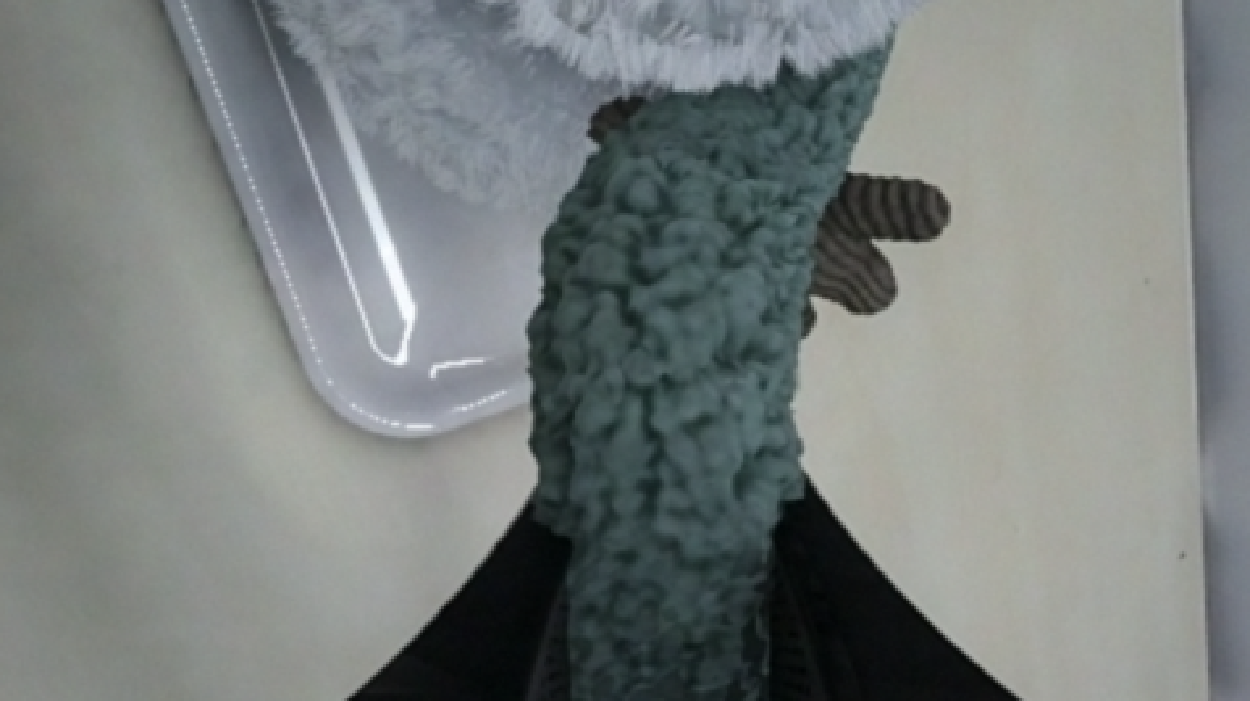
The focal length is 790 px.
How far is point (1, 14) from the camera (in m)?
0.193
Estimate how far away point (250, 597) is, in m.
0.246
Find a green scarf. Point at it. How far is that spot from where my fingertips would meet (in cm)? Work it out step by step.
Where the fingertips would meet: pixel (672, 533), depth ≈ 10.5 cm
Green scarf: pixel (649, 253), depth ≈ 8.7 cm
Forward = object depth - fingertip depth = 8.7 - 10.5 = -1.8 cm
Right of the fingertips ≈ -0.3 cm
Down from the fingertips ≈ -3.3 cm
Straight-line distance = sqrt(forward^2 + right^2 + down^2) = sqrt((-1.8)^2 + (-0.3)^2 + (-3.3)^2) = 3.8 cm
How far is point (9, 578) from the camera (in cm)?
21.6
